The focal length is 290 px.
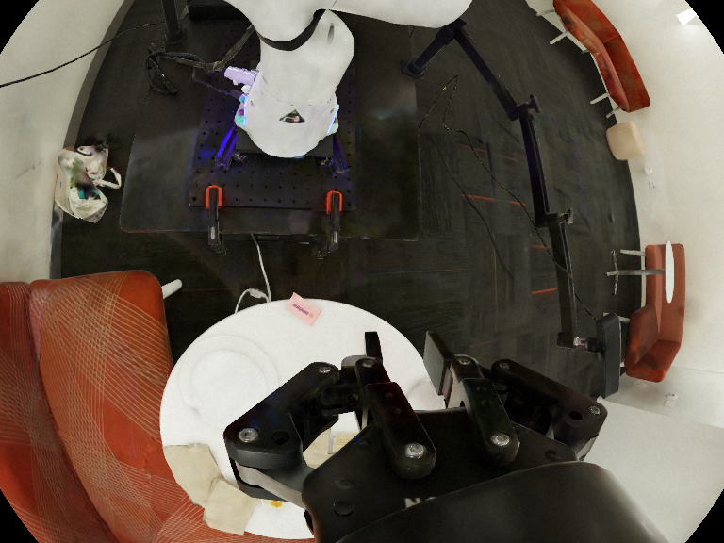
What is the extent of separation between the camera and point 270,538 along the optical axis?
693mm

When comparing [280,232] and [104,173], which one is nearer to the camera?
[280,232]

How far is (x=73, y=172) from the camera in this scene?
26.10 inches

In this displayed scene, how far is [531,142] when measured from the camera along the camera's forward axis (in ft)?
1.44

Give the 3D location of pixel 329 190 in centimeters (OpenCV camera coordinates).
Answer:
(-5.9, -14.7, 51.6)

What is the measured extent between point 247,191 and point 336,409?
44.4 centimetres

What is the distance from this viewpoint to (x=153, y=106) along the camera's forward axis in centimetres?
40.3

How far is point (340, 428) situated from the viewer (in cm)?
53.4

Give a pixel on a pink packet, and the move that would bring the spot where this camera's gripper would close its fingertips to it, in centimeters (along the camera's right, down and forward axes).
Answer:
[298, 302], offset (-13.7, 1.0, 34.3)

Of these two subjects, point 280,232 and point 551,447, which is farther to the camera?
point 280,232

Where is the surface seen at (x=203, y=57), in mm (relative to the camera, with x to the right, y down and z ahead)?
(-337, -455, 434)

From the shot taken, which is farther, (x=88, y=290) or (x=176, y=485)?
(x=176, y=485)

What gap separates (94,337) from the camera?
55.9cm

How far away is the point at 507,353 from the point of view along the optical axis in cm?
170.1

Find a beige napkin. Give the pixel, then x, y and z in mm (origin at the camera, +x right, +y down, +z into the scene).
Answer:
(224, 509), at (-294, 511, 427)

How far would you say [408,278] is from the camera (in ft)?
4.73

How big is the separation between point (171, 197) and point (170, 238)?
790 millimetres

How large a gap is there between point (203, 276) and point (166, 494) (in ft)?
2.84

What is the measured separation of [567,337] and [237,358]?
1.933 ft
